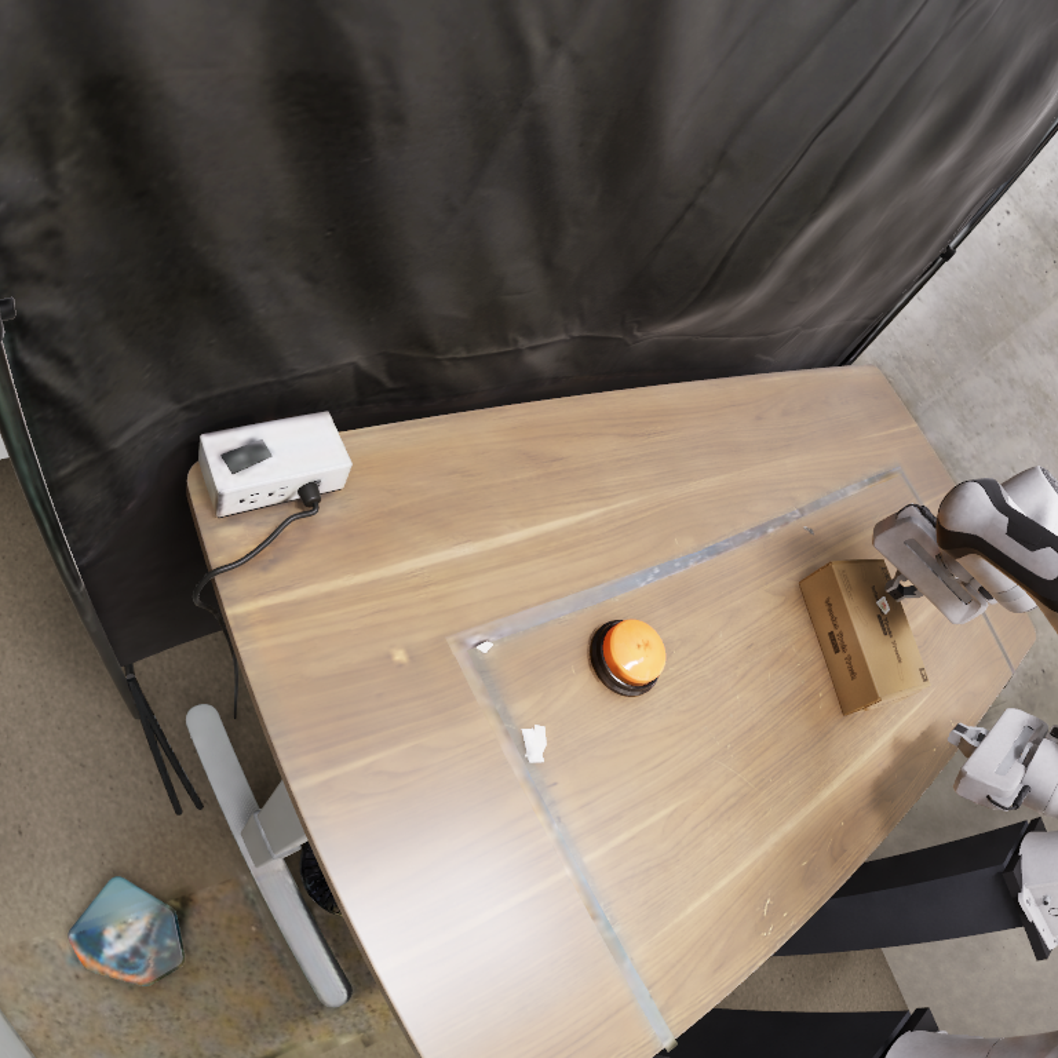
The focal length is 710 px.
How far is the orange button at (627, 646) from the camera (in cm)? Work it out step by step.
Actual size ~ 8.3 cm
Edge pixels: (627, 619), (627, 696)
Size in the image = 696 - 619 = 77 px
Distance = focal length * actual size / size in the image = 710 * 8.3 / 77 = 76.5 cm
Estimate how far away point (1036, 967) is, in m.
1.286
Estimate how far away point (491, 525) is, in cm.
78.2
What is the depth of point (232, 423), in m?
0.685
